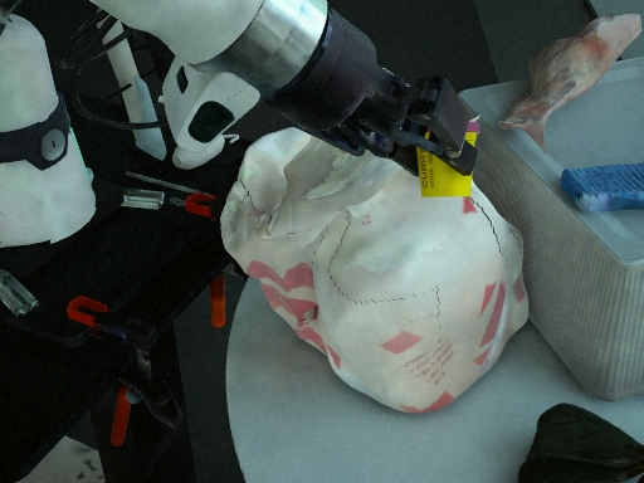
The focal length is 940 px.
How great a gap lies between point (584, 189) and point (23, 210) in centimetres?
59.1

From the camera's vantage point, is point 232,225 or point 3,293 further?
point 3,293

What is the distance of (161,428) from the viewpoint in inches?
48.90

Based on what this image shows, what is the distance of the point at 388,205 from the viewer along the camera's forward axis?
858mm

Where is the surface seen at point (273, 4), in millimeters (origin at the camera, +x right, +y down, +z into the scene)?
(-28, -136, 535)

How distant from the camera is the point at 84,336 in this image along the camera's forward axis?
3.198 ft

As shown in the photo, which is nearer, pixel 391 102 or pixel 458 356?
pixel 391 102

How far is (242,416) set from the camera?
902 millimetres

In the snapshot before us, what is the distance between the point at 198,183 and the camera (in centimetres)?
123.5

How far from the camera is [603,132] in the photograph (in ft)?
3.302

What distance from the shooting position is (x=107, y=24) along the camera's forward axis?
1.975 ft

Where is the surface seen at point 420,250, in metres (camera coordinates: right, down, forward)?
(0.085, 0.008, 0.805)

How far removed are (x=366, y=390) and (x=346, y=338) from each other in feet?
0.329

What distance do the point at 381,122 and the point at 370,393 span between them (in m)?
0.357

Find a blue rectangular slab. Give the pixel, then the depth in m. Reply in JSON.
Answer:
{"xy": [605, 195], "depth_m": 0.876}

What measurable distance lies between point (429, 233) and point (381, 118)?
21.6cm

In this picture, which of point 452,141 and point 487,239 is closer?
point 452,141

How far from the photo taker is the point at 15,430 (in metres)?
0.899
